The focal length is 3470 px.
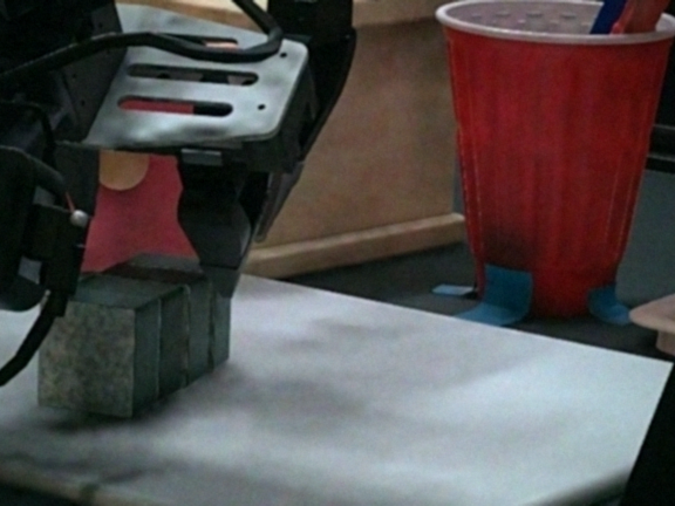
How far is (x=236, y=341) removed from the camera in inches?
50.93

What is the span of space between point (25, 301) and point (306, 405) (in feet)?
0.542

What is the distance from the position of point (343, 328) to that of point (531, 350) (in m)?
0.074

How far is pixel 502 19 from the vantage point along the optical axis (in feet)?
4.673

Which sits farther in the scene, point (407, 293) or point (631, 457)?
point (407, 293)

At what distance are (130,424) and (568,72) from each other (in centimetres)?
26.6

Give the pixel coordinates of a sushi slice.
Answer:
(190, 281)

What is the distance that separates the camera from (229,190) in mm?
1138

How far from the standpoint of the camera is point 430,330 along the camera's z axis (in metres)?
1.323

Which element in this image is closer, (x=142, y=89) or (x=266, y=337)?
(x=142, y=89)

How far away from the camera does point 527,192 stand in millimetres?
1365

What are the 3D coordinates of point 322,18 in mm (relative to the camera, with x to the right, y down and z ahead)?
(-5, -83, 1222)

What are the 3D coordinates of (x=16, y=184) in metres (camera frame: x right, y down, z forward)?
(-0.098, -0.021, 1.061)

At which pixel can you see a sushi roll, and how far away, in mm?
(77, 364), 1184 mm

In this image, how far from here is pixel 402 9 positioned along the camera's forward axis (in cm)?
145.6

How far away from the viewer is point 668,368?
1282 millimetres

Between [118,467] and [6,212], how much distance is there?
0.353ft

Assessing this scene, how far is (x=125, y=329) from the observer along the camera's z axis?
3.853 ft

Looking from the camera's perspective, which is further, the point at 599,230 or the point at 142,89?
the point at 599,230
